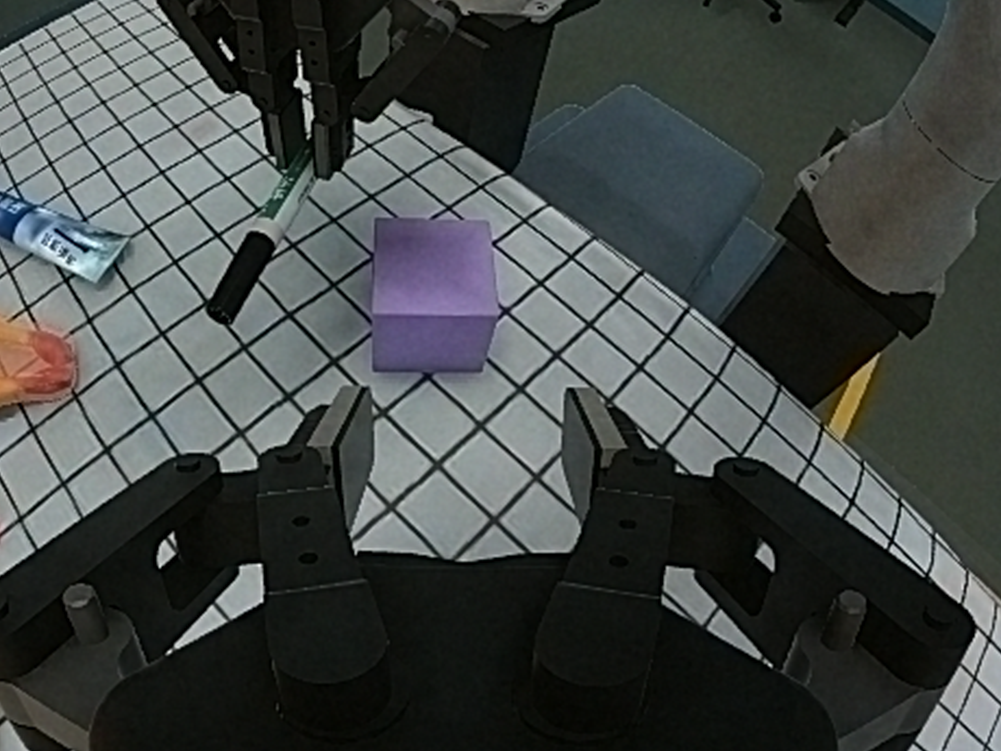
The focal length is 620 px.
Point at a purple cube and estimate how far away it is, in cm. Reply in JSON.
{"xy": [447, 286], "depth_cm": 34.8}
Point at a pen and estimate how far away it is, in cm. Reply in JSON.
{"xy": [273, 218], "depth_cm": 26.1}
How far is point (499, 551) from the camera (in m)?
0.339
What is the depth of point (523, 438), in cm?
38.0
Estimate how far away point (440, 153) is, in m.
0.510
